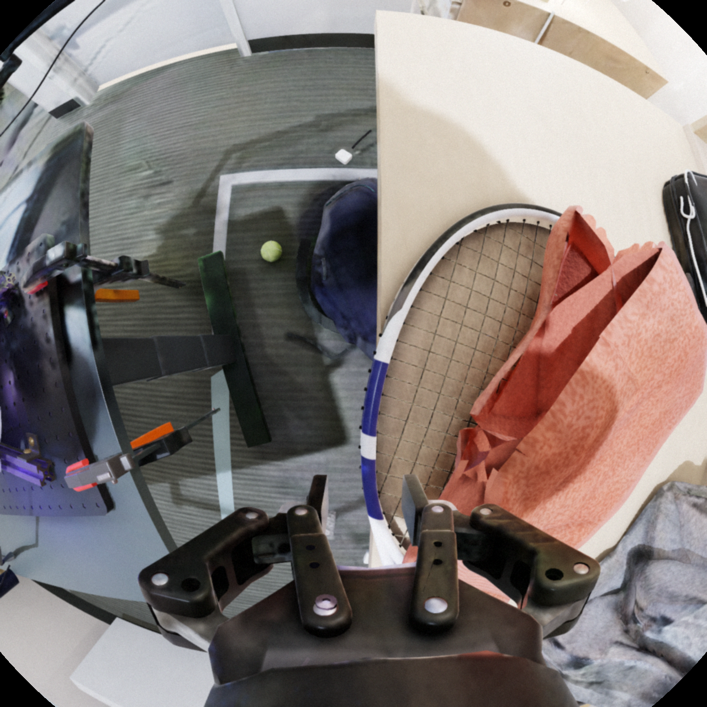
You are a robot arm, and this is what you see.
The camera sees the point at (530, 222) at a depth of 22.7 centimetres.
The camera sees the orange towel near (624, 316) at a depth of 13.9 centimetres.
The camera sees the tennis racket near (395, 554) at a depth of 22.0 centimetres.
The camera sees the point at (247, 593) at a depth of 101.9 centimetres.
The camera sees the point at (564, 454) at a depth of 15.3 centimetres.
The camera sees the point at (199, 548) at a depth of 8.0 centimetres.
